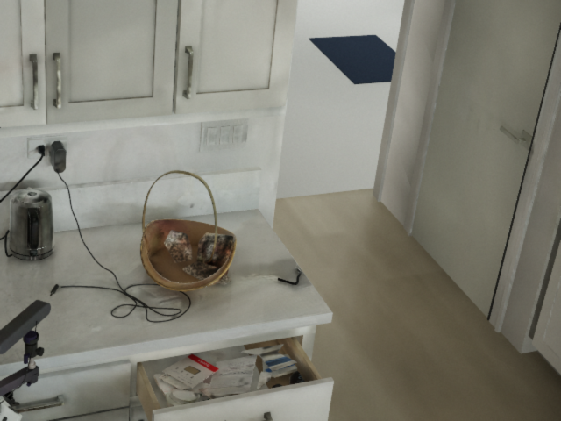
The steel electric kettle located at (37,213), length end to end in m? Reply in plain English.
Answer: 0.20 meters, roughly.
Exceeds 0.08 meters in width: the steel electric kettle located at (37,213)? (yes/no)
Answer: Yes.
